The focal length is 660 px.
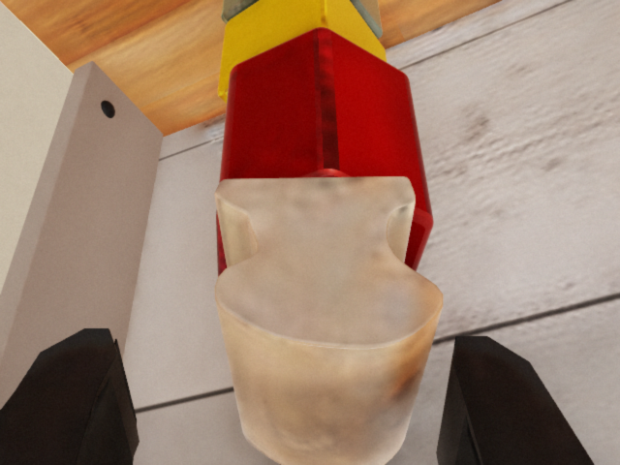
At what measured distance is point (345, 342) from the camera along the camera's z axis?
8.4 centimetres

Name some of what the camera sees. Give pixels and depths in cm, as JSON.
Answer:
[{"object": "natural wood block", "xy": [347, 358], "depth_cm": 8.6}]

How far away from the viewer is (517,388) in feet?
0.321

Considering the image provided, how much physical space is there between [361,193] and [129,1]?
6.26 inches

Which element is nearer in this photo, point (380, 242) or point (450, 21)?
point (380, 242)

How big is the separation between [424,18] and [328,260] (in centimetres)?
16.4

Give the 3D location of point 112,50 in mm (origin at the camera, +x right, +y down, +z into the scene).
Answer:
(-72, -66, 240)

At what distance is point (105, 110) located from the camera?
0.783ft

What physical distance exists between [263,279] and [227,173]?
0.104 feet

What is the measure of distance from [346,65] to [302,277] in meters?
0.052

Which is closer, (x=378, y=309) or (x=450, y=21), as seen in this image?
(x=378, y=309)

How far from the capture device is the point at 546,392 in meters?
0.097

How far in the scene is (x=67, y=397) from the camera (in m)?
0.095

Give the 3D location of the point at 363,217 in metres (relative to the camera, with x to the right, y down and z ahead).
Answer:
(0.008, -0.002, 0.098)

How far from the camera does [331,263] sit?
0.092 metres

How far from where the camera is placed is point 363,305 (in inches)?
3.45

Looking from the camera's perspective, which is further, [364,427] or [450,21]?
[450,21]

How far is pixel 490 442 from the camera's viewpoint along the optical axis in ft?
0.293
